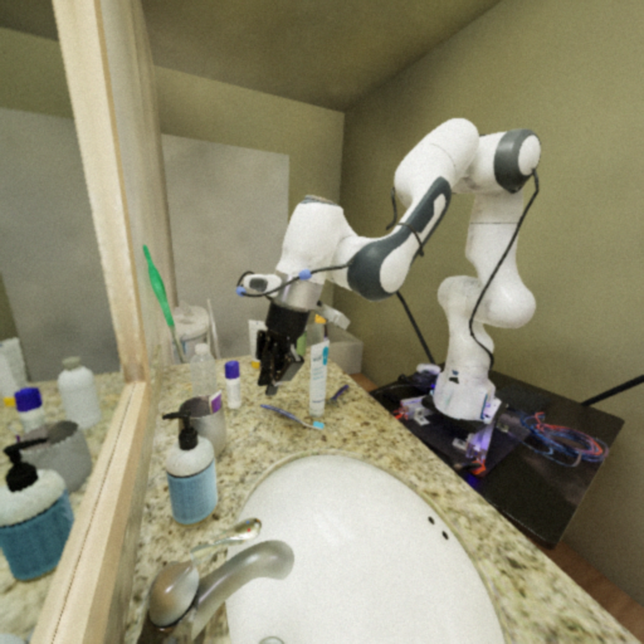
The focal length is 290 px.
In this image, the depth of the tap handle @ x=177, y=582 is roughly 29.0 cm.
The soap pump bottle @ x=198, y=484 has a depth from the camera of 41.5 cm.
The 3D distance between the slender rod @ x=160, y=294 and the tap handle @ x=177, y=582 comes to 75.0 cm.
